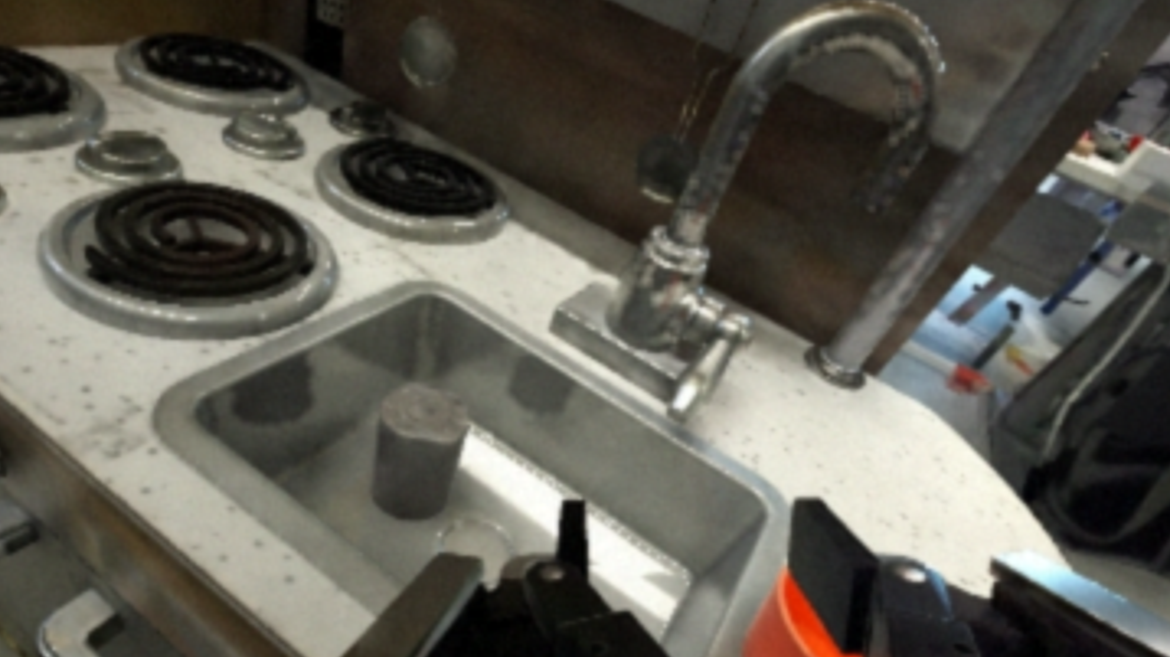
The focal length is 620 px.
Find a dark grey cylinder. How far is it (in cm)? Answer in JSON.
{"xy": [436, 446], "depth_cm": 29.4}
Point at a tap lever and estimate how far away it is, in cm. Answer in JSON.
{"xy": [733, 338], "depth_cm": 32.8}
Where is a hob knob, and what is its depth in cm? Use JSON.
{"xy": [106, 151], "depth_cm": 35.3}
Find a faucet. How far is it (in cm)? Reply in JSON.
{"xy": [841, 34], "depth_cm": 25.6}
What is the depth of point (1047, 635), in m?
0.103
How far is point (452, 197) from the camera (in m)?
0.421
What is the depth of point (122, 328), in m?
0.276
